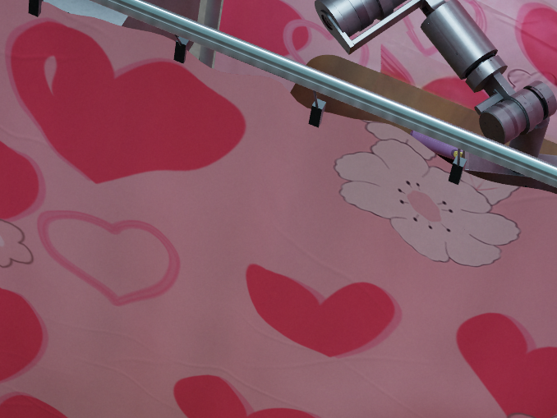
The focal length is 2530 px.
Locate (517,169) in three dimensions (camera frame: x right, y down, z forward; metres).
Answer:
(0.206, -0.034, 2.186)

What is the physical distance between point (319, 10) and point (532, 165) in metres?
1.206

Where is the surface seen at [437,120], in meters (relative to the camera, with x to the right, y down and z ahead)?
(0.138, -0.077, 2.198)

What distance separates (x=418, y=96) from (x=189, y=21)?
4.986ft

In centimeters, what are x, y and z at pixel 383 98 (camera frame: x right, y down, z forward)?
(9.1, -9.7, 220.7)

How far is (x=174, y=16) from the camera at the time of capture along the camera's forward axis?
7.338 ft

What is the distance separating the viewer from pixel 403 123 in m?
2.202

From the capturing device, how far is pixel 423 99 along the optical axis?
3.725 m

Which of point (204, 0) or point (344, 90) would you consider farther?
point (204, 0)

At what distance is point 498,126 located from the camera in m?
3.282

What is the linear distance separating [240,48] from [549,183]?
295mm

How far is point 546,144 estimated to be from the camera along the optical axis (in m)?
3.700

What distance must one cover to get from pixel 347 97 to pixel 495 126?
1.101 meters

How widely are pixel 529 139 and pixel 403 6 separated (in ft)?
0.799

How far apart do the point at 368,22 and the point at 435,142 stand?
35.2 cm

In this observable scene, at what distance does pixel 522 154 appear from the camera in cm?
218.5

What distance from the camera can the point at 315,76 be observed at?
7.262 feet

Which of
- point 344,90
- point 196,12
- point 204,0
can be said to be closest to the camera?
point 344,90

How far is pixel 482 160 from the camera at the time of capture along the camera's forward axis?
3.436 meters

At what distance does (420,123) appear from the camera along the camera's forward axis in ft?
7.209

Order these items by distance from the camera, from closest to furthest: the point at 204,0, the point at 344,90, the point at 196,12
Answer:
the point at 344,90 → the point at 196,12 → the point at 204,0

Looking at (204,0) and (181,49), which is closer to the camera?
(181,49)
